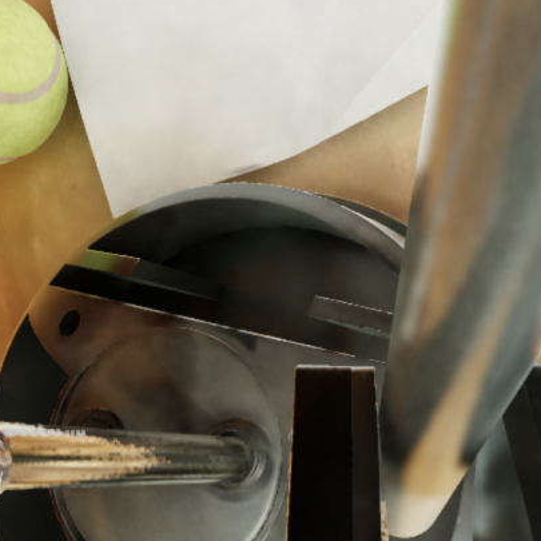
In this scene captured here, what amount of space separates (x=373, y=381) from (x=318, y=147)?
27.7 cm

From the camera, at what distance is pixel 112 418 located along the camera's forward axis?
262 mm

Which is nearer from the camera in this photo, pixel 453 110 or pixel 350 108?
pixel 453 110

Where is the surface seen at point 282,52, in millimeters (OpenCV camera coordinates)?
(4, -75, 357)

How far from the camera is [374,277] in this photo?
321mm

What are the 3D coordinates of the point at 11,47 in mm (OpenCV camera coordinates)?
(-86, -74, 349)

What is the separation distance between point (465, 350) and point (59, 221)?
0.349 metres

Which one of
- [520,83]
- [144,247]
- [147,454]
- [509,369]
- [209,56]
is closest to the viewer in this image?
[520,83]

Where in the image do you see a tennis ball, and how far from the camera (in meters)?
(3, 90), 0.348 meters

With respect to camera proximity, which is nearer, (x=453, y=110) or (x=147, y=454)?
(x=453, y=110)

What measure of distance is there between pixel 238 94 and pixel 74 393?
0.438 ft

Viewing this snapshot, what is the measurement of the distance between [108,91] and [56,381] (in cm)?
10.5

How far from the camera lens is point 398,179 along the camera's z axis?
1.121 feet

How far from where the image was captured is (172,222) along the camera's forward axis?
32.1 centimetres

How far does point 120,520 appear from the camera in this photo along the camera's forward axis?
0.856 ft

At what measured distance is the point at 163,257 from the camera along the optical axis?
1.139ft

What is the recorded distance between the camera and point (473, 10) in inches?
1.17

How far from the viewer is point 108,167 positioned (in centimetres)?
36.1
